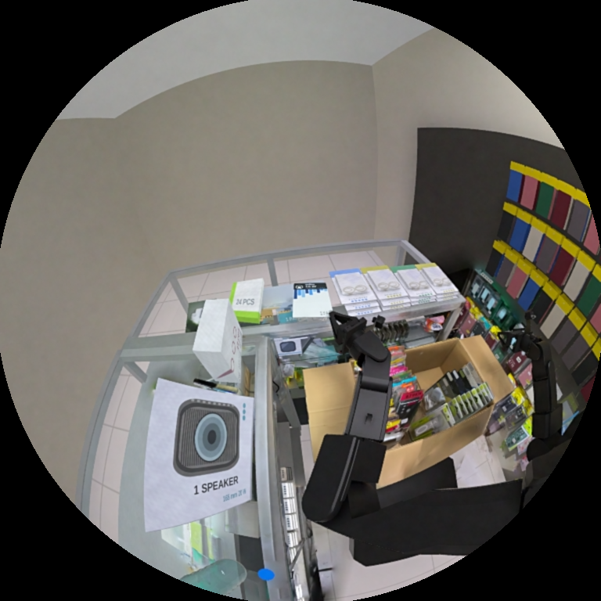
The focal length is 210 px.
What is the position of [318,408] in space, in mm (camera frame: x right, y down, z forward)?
(50, 308, 547)

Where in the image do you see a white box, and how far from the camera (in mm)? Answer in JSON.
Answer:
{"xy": [217, 345], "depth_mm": 402}

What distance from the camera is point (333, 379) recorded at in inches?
24.24

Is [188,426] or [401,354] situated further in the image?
[401,354]

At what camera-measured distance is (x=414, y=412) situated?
0.579 meters

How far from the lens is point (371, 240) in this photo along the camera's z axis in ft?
3.405

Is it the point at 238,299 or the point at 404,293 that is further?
the point at 238,299

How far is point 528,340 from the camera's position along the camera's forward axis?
1.193 ft

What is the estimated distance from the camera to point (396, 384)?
0.594 m

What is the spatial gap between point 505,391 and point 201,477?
3.151 ft

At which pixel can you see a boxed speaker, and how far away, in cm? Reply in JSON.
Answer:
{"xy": [184, 454], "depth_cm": 31.6}

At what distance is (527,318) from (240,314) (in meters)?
0.943

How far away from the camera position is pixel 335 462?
0.266m

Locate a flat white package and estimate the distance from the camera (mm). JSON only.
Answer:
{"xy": [354, 288], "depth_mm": 674}

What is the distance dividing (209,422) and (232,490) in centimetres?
16.1

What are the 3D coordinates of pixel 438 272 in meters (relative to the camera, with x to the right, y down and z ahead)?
(0.550, -0.111, 0.707)

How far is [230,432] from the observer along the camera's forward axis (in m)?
0.365

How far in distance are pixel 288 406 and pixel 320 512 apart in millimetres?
665

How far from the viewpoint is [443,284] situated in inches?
25.67

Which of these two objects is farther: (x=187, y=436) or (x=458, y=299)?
(x=458, y=299)
